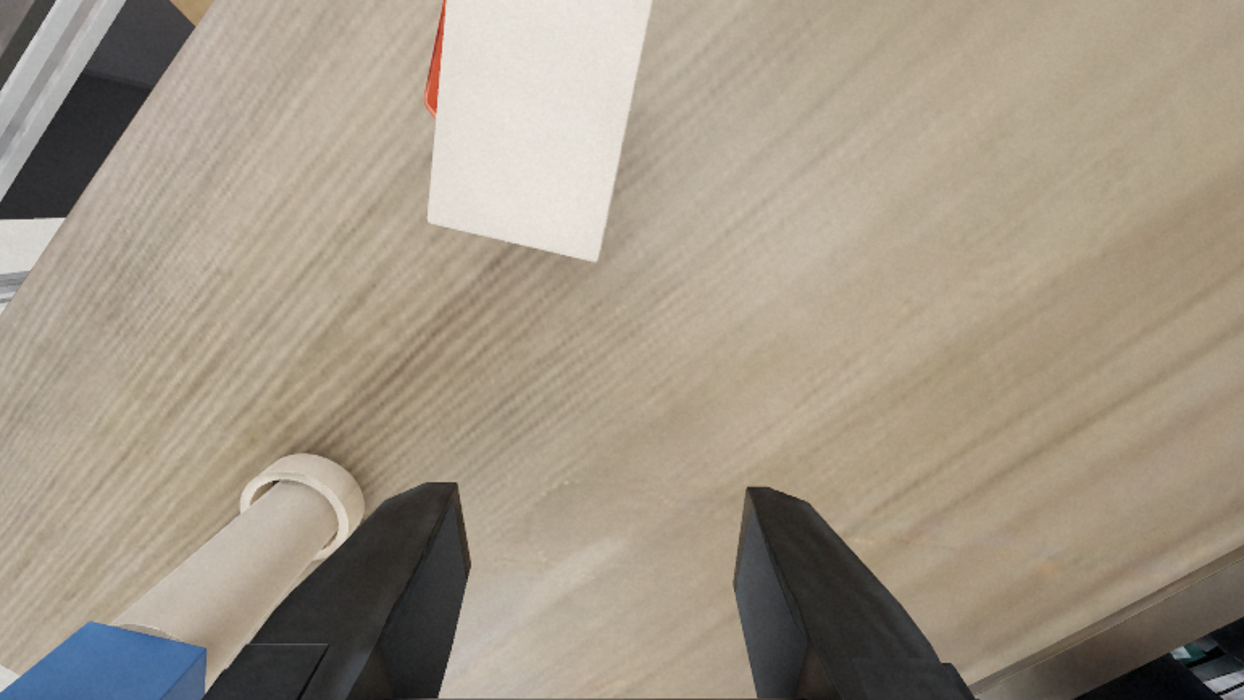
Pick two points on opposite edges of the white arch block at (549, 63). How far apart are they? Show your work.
Actual size ≈ 2.9 cm
Endpoints: (443, 41), (635, 81)
Size in pixels = √((635 - 443)² + (81 - 41)²) = 196 px
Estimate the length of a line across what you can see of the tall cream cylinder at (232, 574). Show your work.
Actual size ≈ 3.0 cm
Endpoints: (200, 546), (271, 607)
Size in pixels = √((271 - 200)² + (607 - 546)²) = 94 px
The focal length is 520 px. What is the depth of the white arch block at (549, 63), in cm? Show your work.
Depth = focal length × actual size / size in pixels = 520 × 2.9 / 196 = 7.7 cm
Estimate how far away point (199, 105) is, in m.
0.170
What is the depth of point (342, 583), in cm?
7.4
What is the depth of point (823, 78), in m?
0.166
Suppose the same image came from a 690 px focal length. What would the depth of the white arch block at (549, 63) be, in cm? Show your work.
Depth = focal length × actual size / size in pixels = 690 × 2.9 / 196 = 10.2 cm
